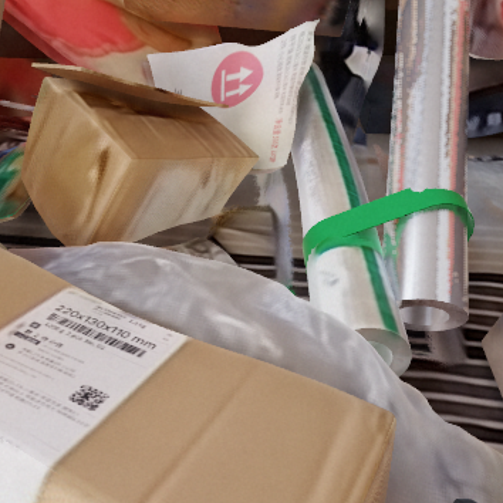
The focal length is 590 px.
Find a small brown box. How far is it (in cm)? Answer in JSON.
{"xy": [151, 147], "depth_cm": 41.3}
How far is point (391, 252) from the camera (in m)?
0.43
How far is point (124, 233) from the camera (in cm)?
43.8
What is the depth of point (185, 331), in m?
0.31
